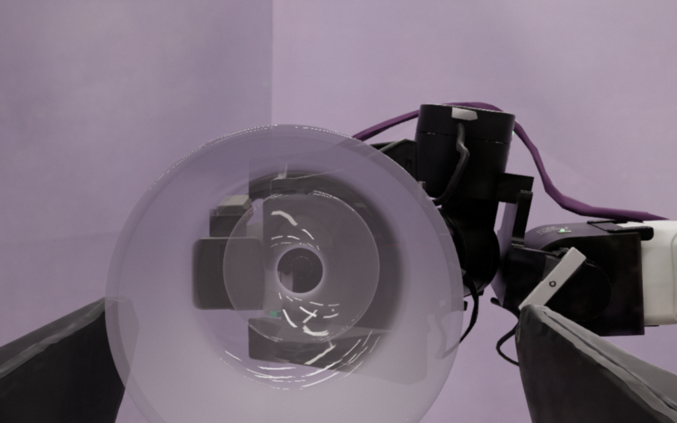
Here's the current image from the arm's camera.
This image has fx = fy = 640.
Prompt: In gripper-forward terms, how far away is the clear glass from the tips? I need it in centimeters. A rough figure will do. Answer in JSON.
Response: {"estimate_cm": 3}

Prompt: Is the clear glass sitting left or right of the fingertips? Answer in JSON.
Response: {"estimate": "left"}

Prompt: Is pixel 590,277 located on the left relative to the gripper in this image? Answer in JSON.
Response: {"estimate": false}

Prompt: Distance between end-effector fingertips and pixel 493,143? I need it in centimeters. A rough figure will do. Answer in JSON.
Response: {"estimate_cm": 25}

Prompt: Should the end effector go left or right so it's aligned with pixel 467,147? Answer in JSON.
Response: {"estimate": "right"}

